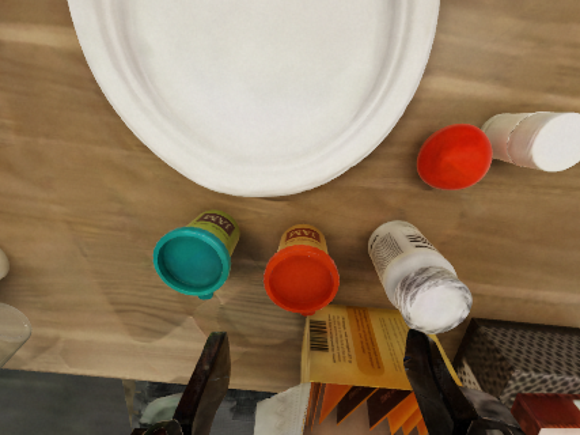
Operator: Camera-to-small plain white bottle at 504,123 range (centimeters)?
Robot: 17
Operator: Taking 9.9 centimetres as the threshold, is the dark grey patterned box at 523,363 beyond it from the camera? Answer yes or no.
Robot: yes
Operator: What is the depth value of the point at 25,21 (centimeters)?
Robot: 19
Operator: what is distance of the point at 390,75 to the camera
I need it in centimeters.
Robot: 17
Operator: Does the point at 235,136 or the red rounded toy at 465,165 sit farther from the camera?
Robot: point at 235,136
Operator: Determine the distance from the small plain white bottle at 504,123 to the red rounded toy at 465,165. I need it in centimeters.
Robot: 5
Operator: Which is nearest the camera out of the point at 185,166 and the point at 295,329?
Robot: point at 185,166
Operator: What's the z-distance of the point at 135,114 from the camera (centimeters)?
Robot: 18
